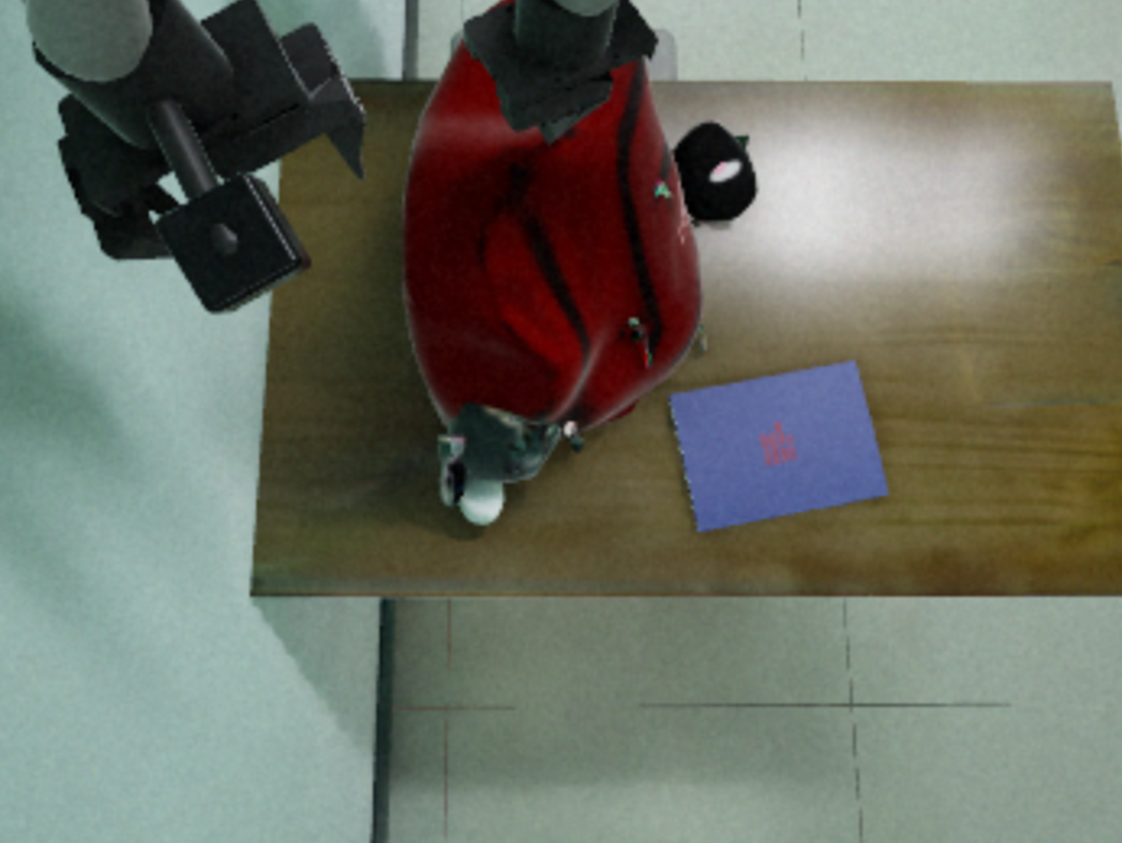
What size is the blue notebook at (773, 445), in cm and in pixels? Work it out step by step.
Physical size ~ 21.0 cm
Edge pixels: (684, 463), (872, 426)
Size in pixels = sqrt((872 - 684)**2 + (463 - 426)**2) = 192 px
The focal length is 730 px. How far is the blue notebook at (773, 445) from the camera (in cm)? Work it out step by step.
Distance from the camera = focal length * physical size / size in pixels = 730 * 21.0 / 192 = 79.8 cm
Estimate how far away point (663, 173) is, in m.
0.65
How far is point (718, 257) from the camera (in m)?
0.84
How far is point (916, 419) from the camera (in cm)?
80.5
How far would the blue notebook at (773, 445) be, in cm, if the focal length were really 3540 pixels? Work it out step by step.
Distance from the camera = focal length * physical size / size in pixels = 3540 * 21.0 / 192 = 387.2 cm
